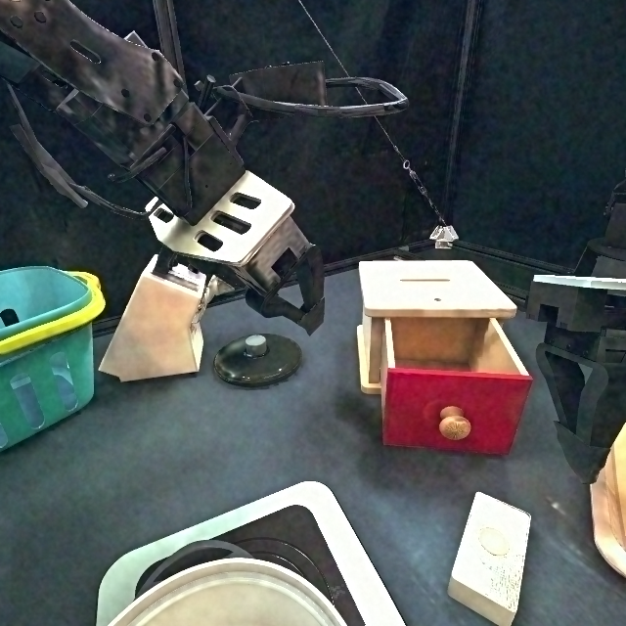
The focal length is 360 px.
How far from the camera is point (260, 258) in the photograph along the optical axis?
0.179 metres

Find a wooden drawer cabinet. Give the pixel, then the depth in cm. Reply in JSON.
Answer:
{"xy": [466, 380], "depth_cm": 29.0}

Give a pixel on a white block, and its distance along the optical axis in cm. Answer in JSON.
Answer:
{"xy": [484, 537], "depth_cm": 24.5}

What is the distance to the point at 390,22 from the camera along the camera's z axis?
651mm

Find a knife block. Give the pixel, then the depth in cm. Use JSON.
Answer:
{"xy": [161, 349], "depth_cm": 42.9}

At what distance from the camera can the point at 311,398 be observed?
41.0 cm

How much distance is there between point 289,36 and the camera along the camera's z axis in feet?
1.860

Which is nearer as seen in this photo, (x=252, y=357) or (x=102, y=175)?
(x=252, y=357)

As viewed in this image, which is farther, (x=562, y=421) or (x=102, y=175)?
(x=102, y=175)

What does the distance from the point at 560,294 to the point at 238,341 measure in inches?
15.19

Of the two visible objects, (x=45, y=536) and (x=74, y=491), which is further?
(x=74, y=491)

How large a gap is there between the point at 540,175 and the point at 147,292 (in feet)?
2.433

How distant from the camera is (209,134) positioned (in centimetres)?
20.0

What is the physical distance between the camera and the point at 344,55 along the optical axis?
2.056 ft

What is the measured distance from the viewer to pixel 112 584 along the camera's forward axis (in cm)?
21.4

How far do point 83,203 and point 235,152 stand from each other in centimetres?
9.6

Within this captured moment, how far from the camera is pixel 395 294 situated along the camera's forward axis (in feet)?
1.282

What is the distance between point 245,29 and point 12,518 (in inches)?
25.17

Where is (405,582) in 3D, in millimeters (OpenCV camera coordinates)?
(61, 179, 242)

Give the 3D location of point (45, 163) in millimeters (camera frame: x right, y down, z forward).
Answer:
(-143, -80, 195)
